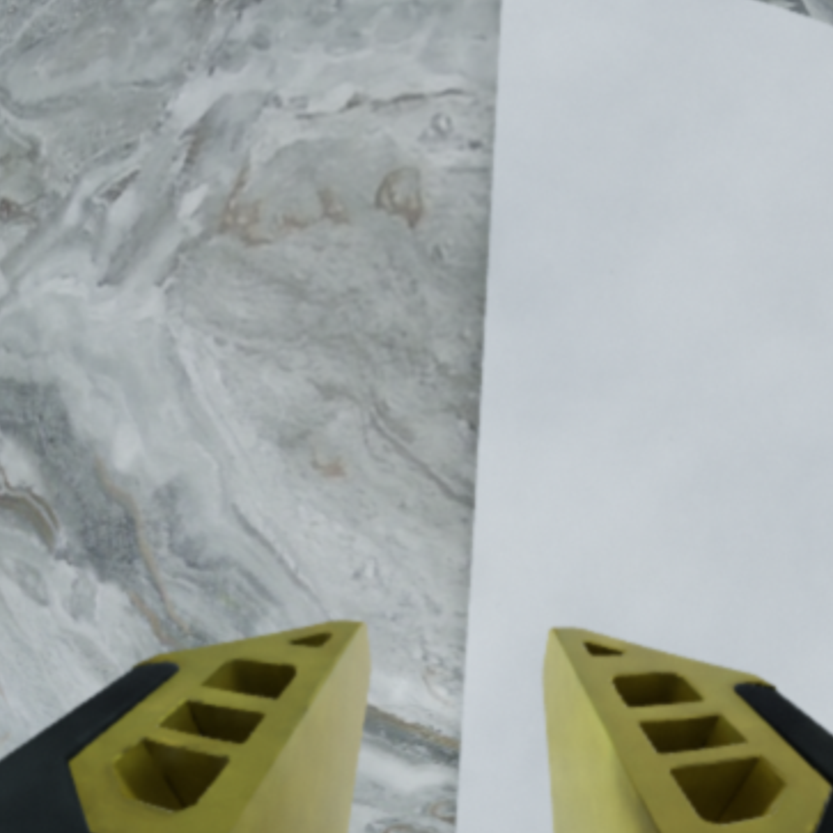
You point straight at the surface at (47, 143) after moving 14.0 cm to the left and 11.0 cm up.
Centering the tool tip on the surface at (489, 645) calls for a sideways translation of 0.7 cm to the right.
Depth-wise, along the approach, the surface at (47, 143) lies in front of the fingers by 8.5 cm.
Measured from the camera, the surface at (489, 645) is 15.3 cm away.
